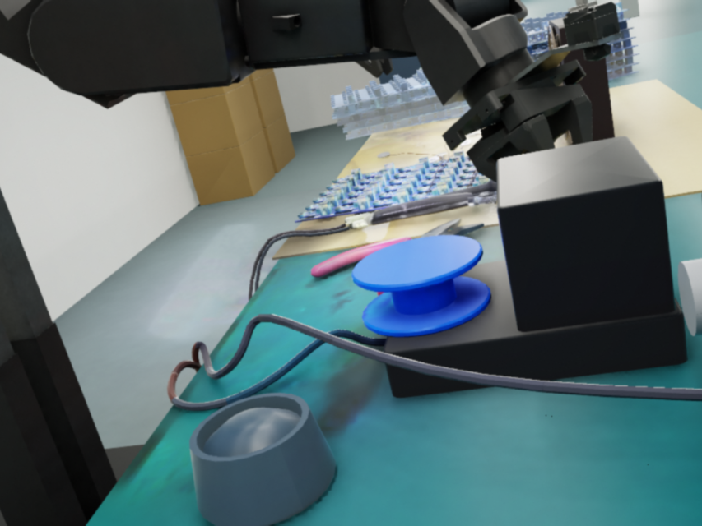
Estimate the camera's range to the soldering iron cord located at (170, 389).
about 44.4cm
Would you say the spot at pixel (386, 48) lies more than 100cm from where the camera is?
no
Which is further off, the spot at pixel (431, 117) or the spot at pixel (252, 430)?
the spot at pixel (431, 117)
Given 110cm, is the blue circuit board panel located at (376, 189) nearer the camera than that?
yes
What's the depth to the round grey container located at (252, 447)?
about 31.4cm
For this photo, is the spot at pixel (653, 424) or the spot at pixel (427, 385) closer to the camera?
the spot at pixel (653, 424)
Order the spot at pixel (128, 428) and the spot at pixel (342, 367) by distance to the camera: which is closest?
the spot at pixel (342, 367)
